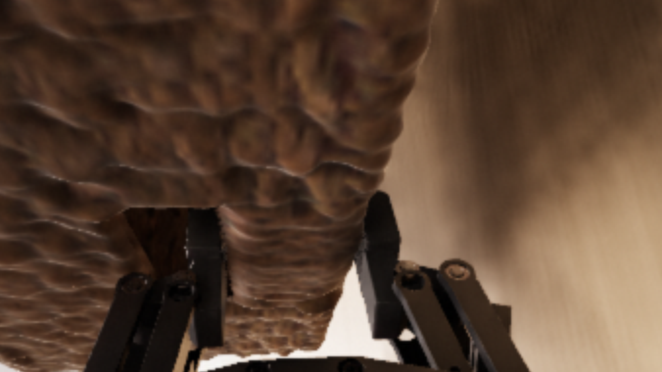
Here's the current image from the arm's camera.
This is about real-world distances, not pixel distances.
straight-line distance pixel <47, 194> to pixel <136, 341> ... 4.3 centimetres
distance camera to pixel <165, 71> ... 8.8 centimetres
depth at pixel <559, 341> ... 21.8 centimetres
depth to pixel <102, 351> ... 12.5 centimetres
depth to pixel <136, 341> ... 14.5 centimetres
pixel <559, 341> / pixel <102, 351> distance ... 14.8 centimetres
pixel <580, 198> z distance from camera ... 21.8 centimetres
